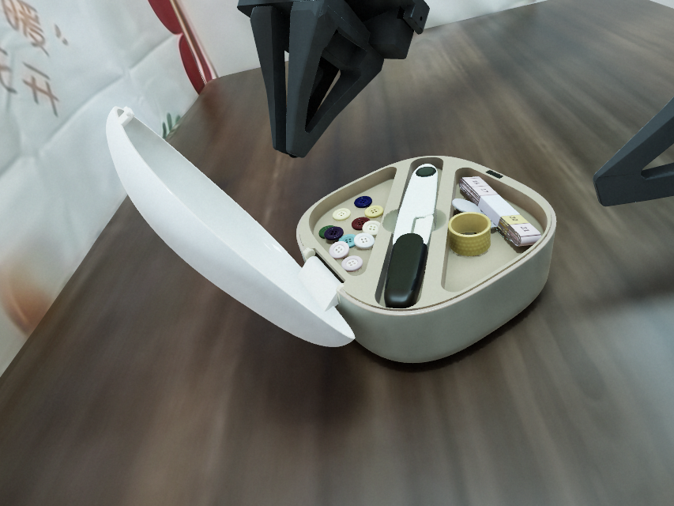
Prompt: What's the extra depth of pixel <448, 75> beyond pixel <215, 408>?
Response: 0.272 m

Prompt: How far away does the yellow ring thimble at <465, 241> sit from the point where this was shot?
Response: 0.204 m

Prompt: Tell me the distance from the viewpoint to the folded tape measure at <471, 188>.
Response: 0.238 m

